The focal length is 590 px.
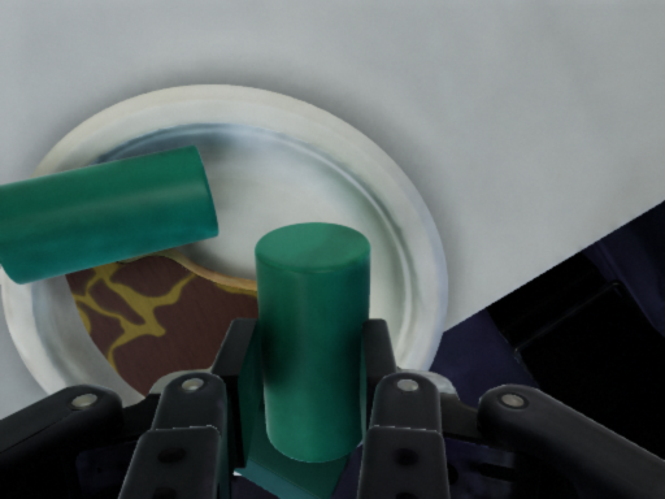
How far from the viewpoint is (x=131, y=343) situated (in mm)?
207

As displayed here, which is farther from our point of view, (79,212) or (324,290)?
(79,212)

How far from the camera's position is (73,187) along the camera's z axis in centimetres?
16.5

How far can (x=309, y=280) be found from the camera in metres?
0.136

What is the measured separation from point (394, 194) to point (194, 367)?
9.6 centimetres

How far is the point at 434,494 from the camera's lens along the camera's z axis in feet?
0.240

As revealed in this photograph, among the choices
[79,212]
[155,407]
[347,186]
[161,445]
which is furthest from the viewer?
[347,186]

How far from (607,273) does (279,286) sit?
1.091m

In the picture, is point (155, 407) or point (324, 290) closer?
point (155, 407)

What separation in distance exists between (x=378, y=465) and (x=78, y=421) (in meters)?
0.053

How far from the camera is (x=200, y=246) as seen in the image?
8.16 inches

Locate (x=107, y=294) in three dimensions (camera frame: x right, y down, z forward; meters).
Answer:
(-0.076, 0.015, 0.199)

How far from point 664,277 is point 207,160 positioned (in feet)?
3.719

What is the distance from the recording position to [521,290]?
0.401m

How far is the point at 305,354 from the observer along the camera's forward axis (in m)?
0.145

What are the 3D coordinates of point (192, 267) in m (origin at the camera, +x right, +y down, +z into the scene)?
(-0.049, 0.006, 0.204)

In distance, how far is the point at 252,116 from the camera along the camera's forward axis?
0.175 m
